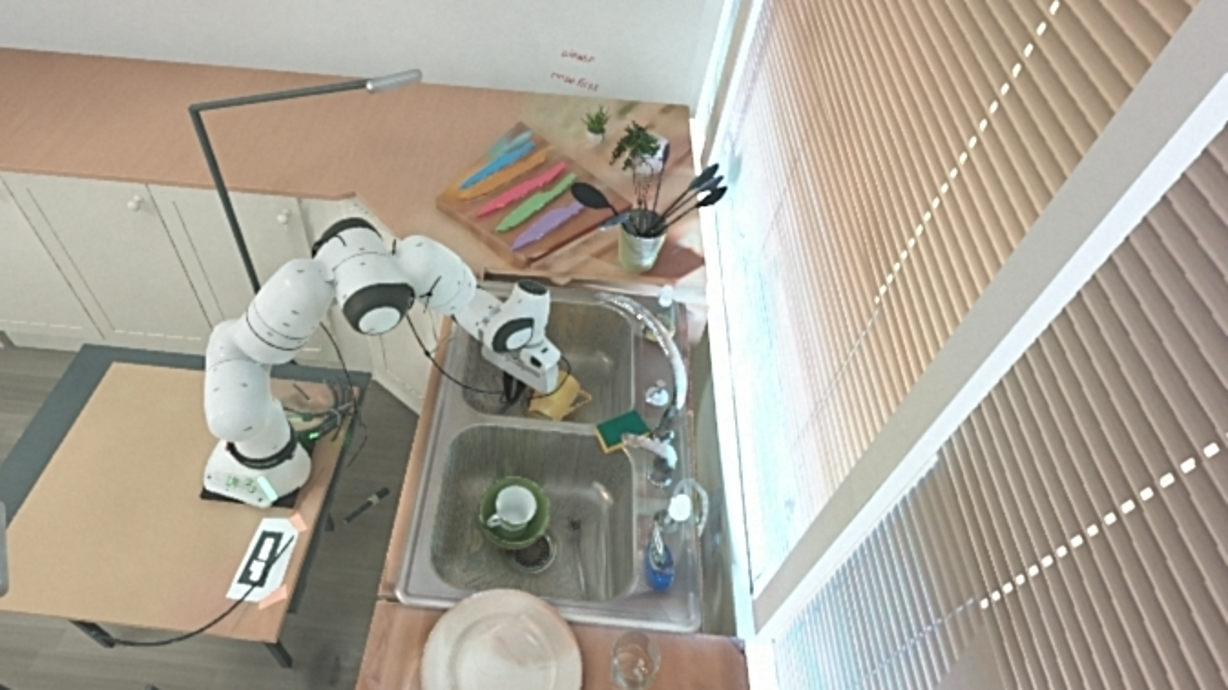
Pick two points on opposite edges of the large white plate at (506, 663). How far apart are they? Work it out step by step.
Actual size ≈ 26.6 cm
Edges: (421, 672), (581, 672)
Size in pixels = 581 - 421 = 160 px
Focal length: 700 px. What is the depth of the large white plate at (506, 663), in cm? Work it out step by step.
Depth = focal length × actual size / size in pixels = 700 × 26.6 / 160 = 116.4 cm
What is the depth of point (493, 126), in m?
2.231
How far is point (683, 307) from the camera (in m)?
1.755
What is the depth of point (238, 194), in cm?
203.8
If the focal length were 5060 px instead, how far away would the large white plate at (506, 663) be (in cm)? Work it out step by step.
Depth = focal length × actual size / size in pixels = 5060 × 26.6 / 160 = 841.2 cm
